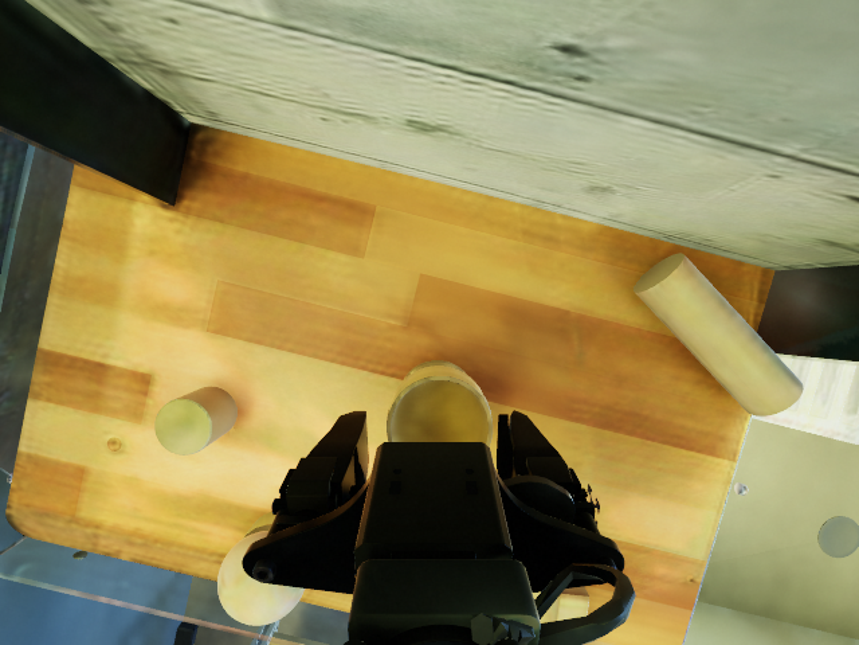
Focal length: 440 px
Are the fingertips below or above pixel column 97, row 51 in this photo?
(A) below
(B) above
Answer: (A)
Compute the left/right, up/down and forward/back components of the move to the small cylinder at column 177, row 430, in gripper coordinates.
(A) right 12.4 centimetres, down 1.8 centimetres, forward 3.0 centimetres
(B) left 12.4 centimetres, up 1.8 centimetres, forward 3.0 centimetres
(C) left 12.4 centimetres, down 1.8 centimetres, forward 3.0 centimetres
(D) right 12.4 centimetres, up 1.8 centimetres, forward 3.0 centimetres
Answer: (C)
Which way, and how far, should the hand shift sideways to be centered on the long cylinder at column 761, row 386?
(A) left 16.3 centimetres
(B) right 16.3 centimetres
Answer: (B)
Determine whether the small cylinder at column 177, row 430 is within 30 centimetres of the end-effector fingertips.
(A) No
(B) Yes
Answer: (B)
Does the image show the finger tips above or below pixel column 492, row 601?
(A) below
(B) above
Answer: (B)
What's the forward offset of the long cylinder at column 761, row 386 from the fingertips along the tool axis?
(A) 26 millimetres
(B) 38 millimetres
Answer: (B)
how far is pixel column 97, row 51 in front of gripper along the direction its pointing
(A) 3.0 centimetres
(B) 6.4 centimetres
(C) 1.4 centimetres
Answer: (A)
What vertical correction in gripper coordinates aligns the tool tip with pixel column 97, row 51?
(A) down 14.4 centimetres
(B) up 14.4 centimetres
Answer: (B)
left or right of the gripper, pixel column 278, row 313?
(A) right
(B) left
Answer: (B)
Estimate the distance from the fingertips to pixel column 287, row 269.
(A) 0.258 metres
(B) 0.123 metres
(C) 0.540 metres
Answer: (B)
